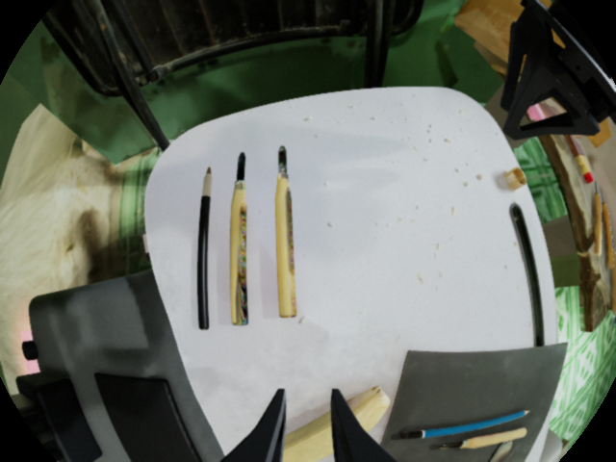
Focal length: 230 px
**Question:** For this image, determine the depth of the blue pencil seen at x=450, y=431. Answer in m. Reply in plain English.
**Answer:** Depth: 0.125 metres.

**Question:** Depth of the surface at x=542, y=105 from the viewer in m? Reply in plain English.
**Answer:** Looks like 0.177 metres.

**Question:** what is distance between the blue pencil seen at x=450, y=431 and the tan carving chisel seen at x=238, y=263
Answer in m. Reply in plain English.
**Answer:** About 0.237 metres, straight-line.

